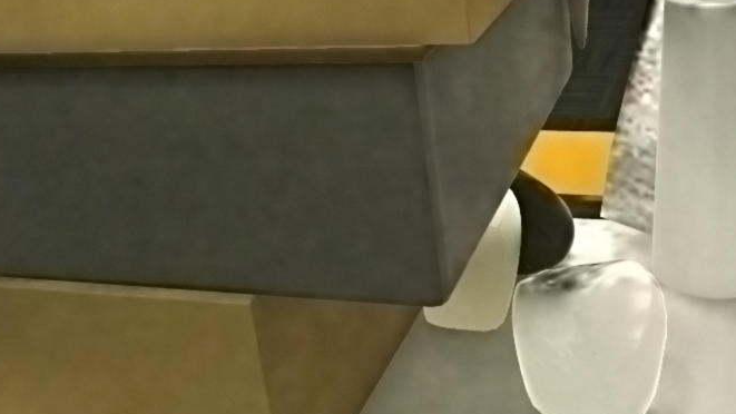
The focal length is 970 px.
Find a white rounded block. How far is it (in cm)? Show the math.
Location: (620, 332)
Edge pixels: (518, 359), (665, 340)
Span in the image = sqrt((665 - 518)**2 + (359 - 340)**2) = 148 px
Real span ~ 8.0 cm
Distance = focal length * real span / span in the image = 970 * 8.0 / 148 = 52.4 cm
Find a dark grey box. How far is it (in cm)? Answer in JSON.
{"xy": [81, 154], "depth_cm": 42.2}
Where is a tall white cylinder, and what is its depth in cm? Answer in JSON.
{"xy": [694, 104], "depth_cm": 59.2}
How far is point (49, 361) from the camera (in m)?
0.47
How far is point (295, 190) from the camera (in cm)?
40.1
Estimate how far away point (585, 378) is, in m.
0.49
